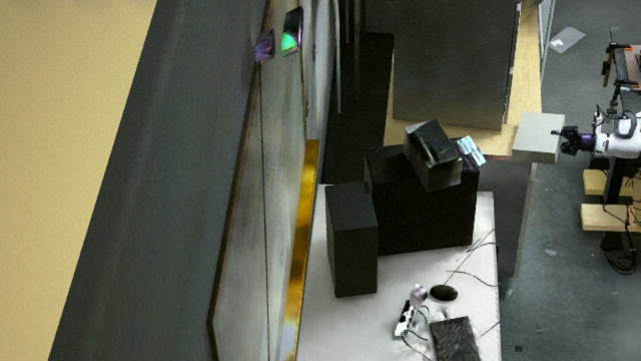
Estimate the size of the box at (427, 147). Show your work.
Physical size ≈ 26.6 cm
Opposite edges: (414, 124), (450, 186)
Apparent size = sqrt((450 - 414)^2 + (186 - 124)^2) = 72 px
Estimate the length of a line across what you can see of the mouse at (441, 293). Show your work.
Physical size ≈ 10.4 cm
Opposite edges: (429, 293), (457, 293)
Apparent size = 457 - 429 = 28 px
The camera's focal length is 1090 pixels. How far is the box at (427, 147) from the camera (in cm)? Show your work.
Depth = focal length * physical size / apparent size = 1090 * 26.6 / 72 = 402.7 cm
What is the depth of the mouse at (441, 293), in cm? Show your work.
Depth = focal length * physical size / apparent size = 1090 * 10.4 / 28 = 404.9 cm
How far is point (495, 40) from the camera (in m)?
4.13
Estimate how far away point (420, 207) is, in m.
4.07
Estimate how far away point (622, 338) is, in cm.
478.9
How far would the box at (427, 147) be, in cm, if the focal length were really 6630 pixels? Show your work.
Depth = focal length * physical size / apparent size = 6630 * 26.6 / 72 = 2449.4 cm
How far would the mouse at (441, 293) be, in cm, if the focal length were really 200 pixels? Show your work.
Depth = focal length * physical size / apparent size = 200 * 10.4 / 28 = 74.3 cm
